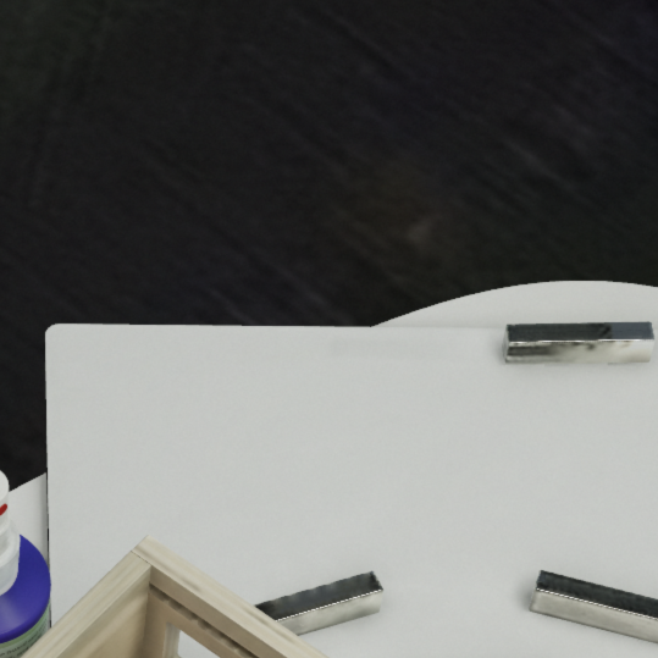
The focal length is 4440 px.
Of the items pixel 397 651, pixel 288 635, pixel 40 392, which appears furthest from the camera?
pixel 40 392

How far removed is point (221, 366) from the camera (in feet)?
5.775

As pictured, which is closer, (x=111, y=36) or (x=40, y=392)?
(x=40, y=392)

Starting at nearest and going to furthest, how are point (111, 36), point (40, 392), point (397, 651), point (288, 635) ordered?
point (288, 635) < point (397, 651) < point (40, 392) < point (111, 36)

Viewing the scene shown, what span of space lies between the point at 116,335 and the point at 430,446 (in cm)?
13.3

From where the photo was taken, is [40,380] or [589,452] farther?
[40,380]

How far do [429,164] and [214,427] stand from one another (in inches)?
46.42

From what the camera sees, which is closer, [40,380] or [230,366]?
[230,366]

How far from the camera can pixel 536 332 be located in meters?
1.767

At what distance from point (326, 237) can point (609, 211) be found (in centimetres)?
18.9

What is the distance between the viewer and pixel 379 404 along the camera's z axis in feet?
5.759

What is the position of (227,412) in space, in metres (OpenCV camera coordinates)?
(-0.040, 0.033, 1.746)

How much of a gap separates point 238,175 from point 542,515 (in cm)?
117.7

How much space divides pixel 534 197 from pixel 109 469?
1201mm

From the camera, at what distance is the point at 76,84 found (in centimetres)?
292.0

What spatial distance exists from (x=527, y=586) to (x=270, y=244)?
3.799 feet

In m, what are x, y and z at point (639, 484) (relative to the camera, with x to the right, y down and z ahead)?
(0.122, 0.061, 1.742)

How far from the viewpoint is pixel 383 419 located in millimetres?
1751

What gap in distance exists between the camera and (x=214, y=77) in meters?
2.936

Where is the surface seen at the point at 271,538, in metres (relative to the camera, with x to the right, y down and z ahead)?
(-0.022, 0.081, 1.707)

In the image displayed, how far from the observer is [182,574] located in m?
1.523

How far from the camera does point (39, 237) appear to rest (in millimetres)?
2832

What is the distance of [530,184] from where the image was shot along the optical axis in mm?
2901
